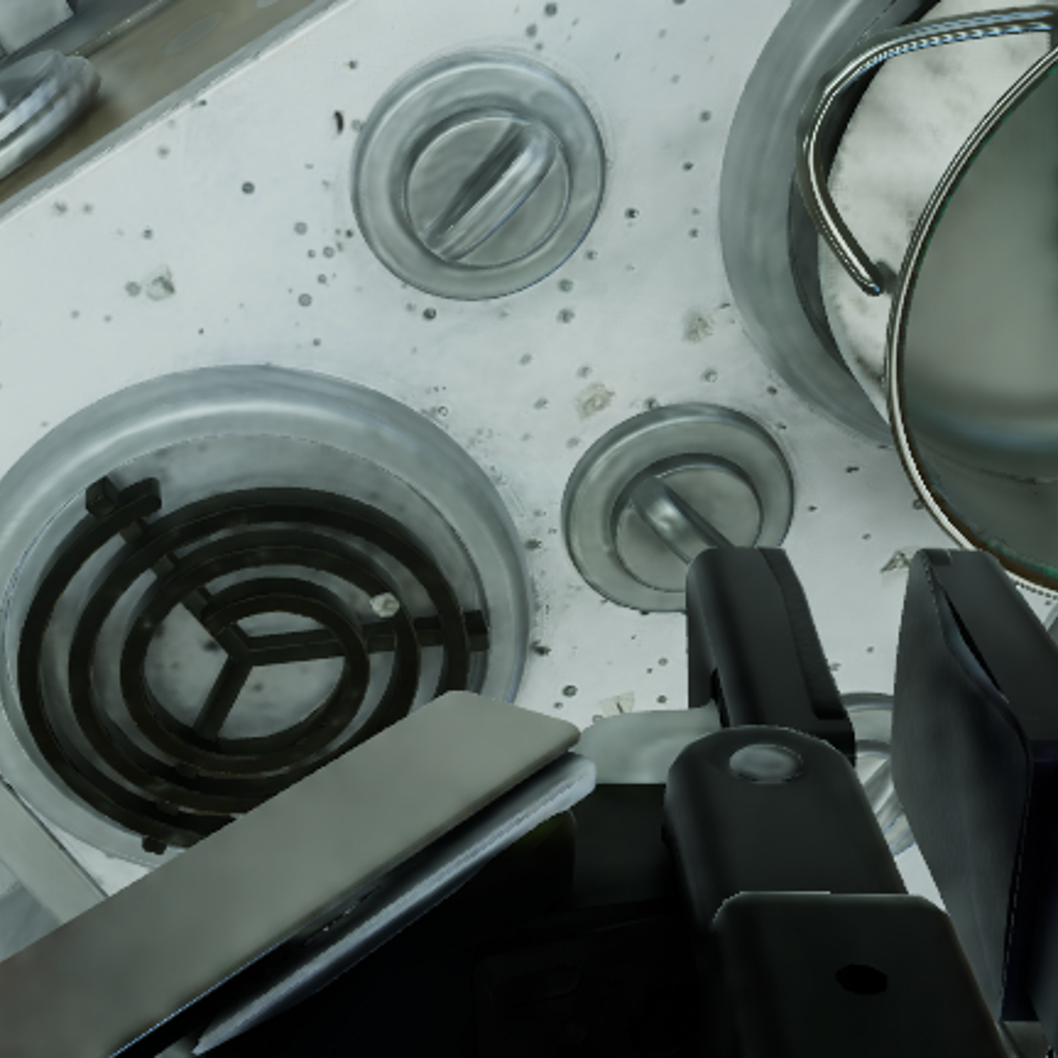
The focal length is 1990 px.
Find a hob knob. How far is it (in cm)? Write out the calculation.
Pixel: (500, 192)
Opposite edges: (409, 225), (563, 148)
Span in pixels = √((563 − 409)² + (225 − 148)²) = 172 px
Actual span ≈ 3.5 cm
Depth = focal length × actual span / span in pixels = 1990 × 3.5 / 172 = 40.5 cm
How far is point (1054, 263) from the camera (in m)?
0.415
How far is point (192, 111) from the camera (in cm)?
40.6
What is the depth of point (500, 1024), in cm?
11.8
